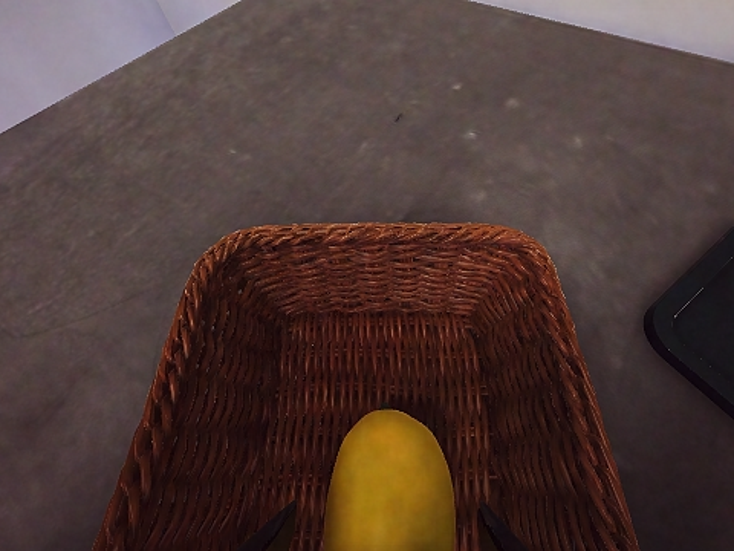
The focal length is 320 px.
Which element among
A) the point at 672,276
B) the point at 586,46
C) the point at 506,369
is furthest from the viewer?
the point at 586,46

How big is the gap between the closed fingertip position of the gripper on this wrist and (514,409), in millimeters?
78

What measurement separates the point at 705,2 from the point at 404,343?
0.498m

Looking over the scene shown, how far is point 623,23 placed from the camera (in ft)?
1.187

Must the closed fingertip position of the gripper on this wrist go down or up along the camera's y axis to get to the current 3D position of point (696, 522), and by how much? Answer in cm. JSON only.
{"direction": "down", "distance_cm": 3.2}

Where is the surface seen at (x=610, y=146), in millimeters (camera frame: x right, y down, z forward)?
(236, -124, 281)

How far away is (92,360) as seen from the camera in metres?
0.238

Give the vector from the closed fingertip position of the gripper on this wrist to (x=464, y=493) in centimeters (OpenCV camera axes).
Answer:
(4.0, 1.4, 2.9)

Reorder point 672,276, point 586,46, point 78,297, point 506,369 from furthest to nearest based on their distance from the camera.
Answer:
point 586,46, point 78,297, point 672,276, point 506,369

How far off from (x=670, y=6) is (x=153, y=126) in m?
0.585

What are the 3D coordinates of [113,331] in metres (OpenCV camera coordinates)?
(-0.171, 0.039, 0.247)

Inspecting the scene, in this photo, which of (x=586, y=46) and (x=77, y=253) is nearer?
(x=77, y=253)

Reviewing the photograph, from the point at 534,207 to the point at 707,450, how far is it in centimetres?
19.1

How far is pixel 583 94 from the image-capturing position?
1.056ft

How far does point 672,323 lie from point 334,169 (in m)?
0.287

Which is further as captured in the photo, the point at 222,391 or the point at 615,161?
the point at 615,161

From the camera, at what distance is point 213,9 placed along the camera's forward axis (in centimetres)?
78.4

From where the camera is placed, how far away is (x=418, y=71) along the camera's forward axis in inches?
14.56

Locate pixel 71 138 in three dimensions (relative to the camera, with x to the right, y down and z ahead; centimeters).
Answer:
(-29.2, -13.8, 36.4)

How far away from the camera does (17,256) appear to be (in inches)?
11.48

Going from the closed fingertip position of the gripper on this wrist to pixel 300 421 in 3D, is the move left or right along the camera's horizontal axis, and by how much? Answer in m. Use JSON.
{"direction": "left", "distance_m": 0.046}

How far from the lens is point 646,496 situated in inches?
6.11

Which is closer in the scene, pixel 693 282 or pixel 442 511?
pixel 442 511

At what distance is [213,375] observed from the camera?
0.561 feet

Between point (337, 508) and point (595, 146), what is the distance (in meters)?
0.352

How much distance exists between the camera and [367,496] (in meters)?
0.119

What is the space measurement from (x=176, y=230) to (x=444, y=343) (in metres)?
0.236
